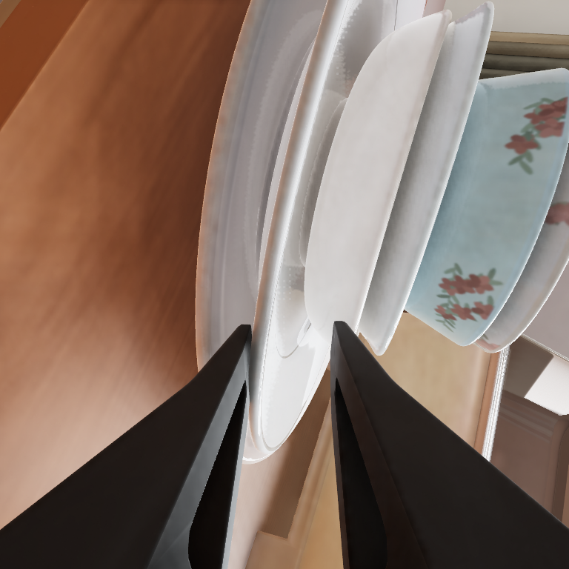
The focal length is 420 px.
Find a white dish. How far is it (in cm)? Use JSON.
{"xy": [390, 104], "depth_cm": 12.5}
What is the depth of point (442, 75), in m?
0.127
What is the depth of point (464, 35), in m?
0.130
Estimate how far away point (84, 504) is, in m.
0.049
